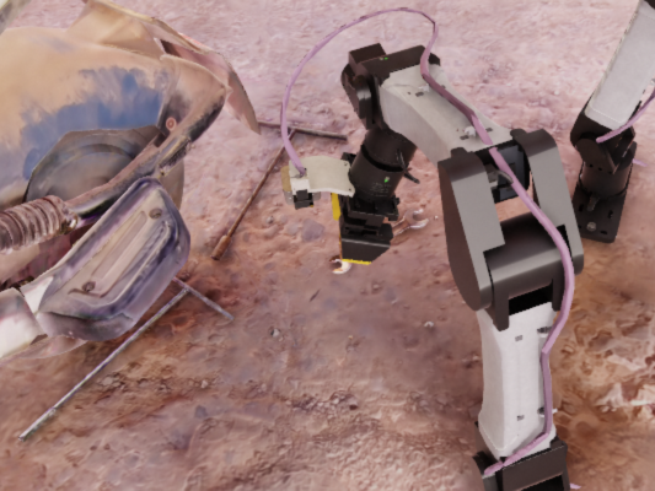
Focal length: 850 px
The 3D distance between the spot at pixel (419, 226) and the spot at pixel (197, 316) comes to 33.8 cm.
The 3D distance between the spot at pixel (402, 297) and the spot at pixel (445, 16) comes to 62.7 cm.
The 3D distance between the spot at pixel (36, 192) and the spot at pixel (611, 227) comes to 75.0 cm.
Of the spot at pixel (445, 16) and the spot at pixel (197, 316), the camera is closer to the spot at pixel (197, 316).
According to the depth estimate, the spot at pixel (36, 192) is 93.3 cm from the camera.
